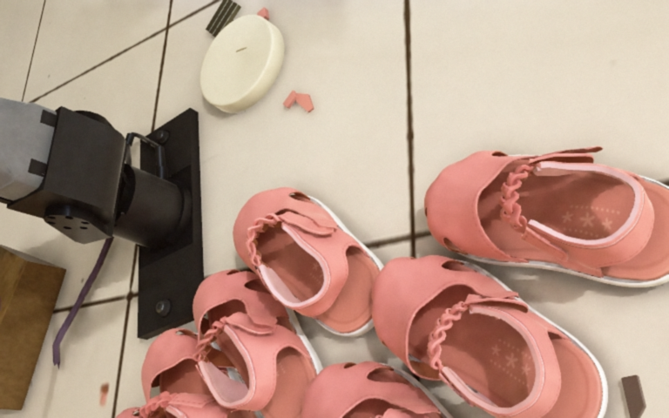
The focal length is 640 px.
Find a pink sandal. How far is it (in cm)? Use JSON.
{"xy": [589, 220], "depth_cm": 34.7}
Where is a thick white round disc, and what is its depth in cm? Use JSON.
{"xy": [245, 46], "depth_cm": 58.8}
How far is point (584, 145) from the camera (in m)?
0.379
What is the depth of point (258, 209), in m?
0.466
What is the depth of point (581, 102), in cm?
38.9
